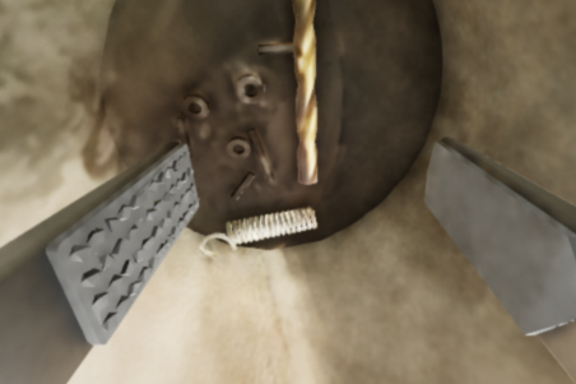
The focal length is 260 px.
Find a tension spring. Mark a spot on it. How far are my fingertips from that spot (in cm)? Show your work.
Where the fingertips would meet: at (311, 175), depth ≈ 9.3 cm
Tension spring: at (286, 220), depth ≈ 14.0 cm
Ahead = object depth − fingertip depth = 14.0 − 9.3 = 4.7 cm
Right of the fingertips ≈ -1.3 cm
Down from the fingertips ≈ 2.8 cm
Straight-line distance = √(ahead² + right² + down²) = √(4.7² + (-1.3)² + 2.8²) = 5.6 cm
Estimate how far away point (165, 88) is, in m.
0.120
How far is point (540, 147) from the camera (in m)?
0.092
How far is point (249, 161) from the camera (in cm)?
14.0
